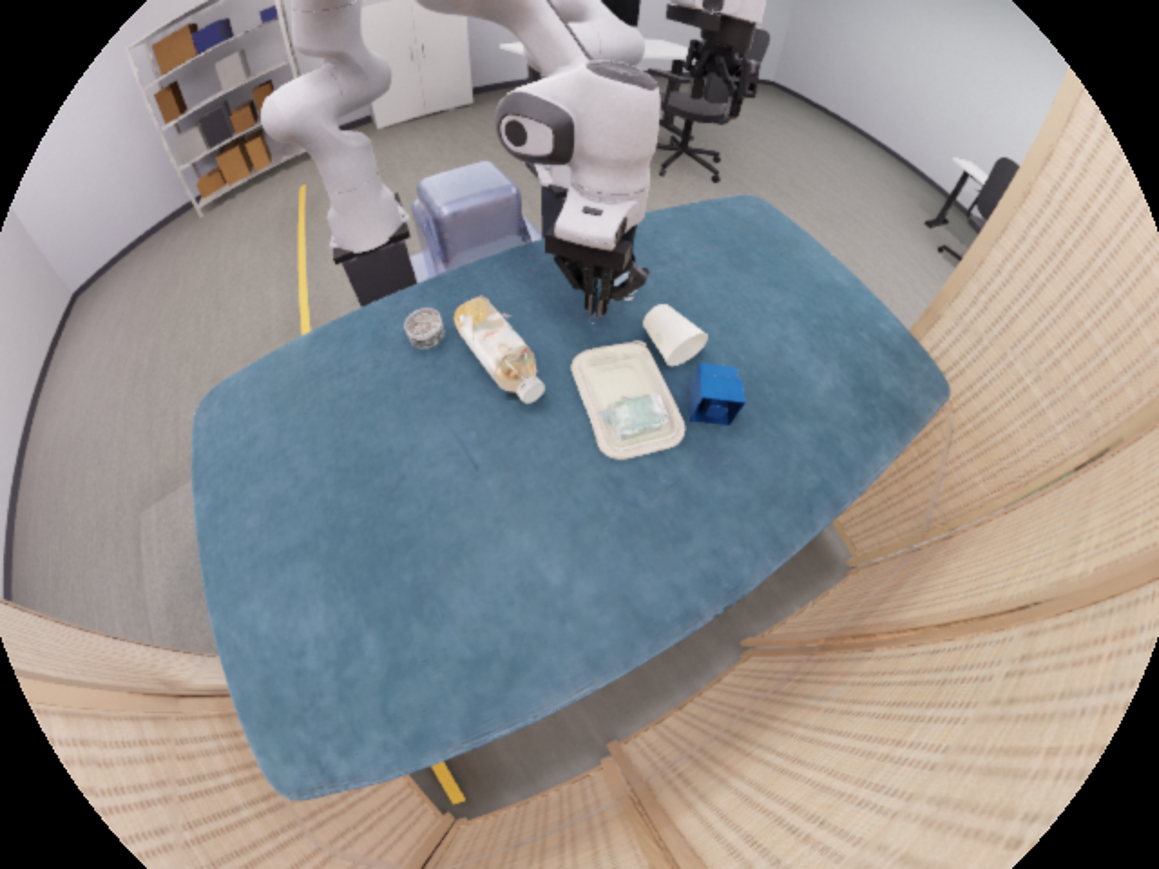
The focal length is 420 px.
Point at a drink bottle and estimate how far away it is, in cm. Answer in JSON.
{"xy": [507, 373], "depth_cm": 54.5}
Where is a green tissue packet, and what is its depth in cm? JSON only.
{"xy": [649, 415], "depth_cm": 55.7}
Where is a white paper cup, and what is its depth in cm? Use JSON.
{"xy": [663, 332], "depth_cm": 59.7}
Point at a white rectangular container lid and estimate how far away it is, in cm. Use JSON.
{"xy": [598, 390], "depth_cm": 59.8}
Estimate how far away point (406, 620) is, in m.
0.437
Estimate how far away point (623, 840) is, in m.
0.445
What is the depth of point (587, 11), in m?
0.529
